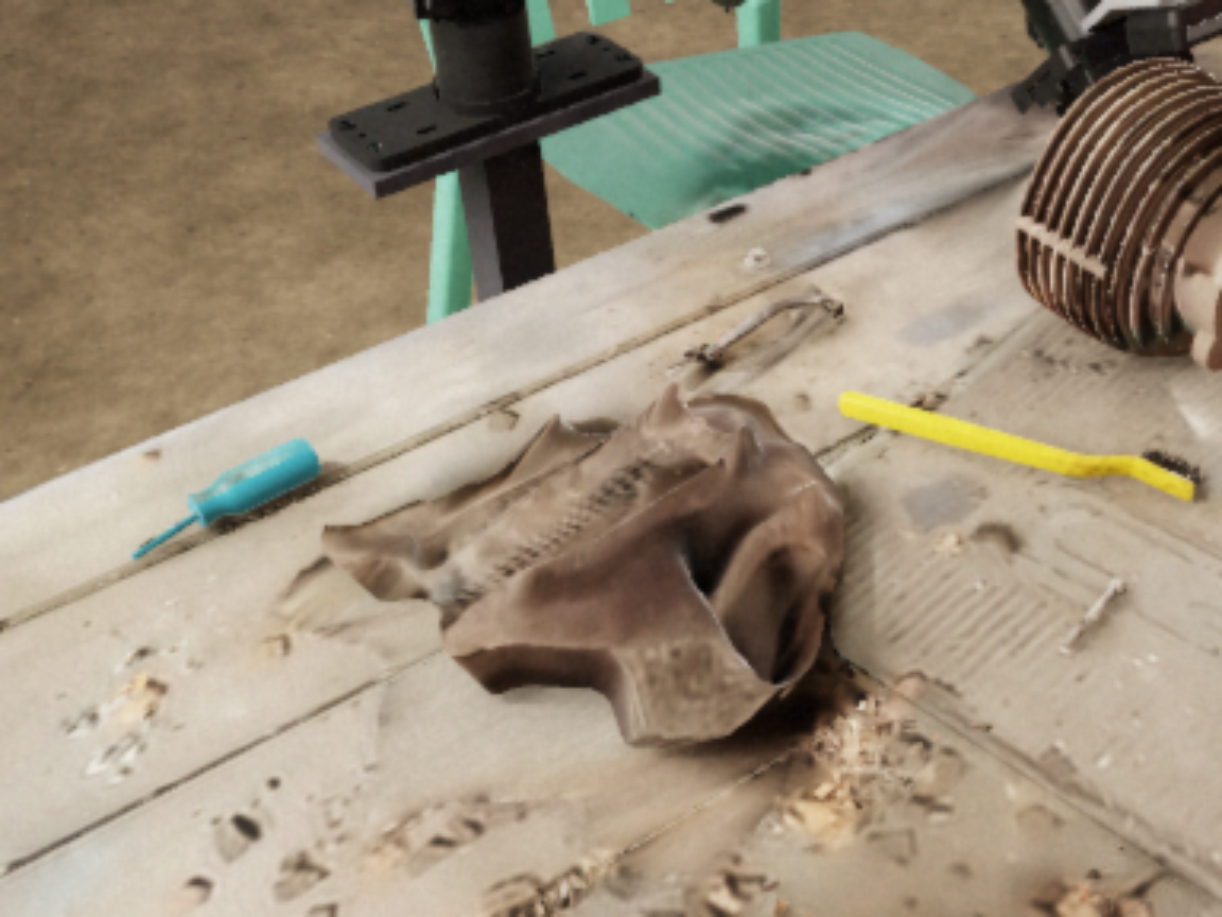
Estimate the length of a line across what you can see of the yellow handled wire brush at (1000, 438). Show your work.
Actual size ≈ 17.1 cm
Edges: (840, 405), (1202, 480)
Size in pixels = sqrt((1202 - 840)^2 + (480 - 405)^2) = 370 px
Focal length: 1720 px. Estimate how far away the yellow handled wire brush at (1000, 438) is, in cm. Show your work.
Distance from the camera = focal length * actual size / size in pixels = 1720 * 17.1 / 370 = 79.5 cm
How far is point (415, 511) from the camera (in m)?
0.784
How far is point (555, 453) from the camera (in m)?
0.803
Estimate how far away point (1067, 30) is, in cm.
95.0
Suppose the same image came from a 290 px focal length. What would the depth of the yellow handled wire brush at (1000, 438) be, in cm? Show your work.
Distance from the camera = focal length * actual size / size in pixels = 290 * 17.1 / 370 = 13.4 cm
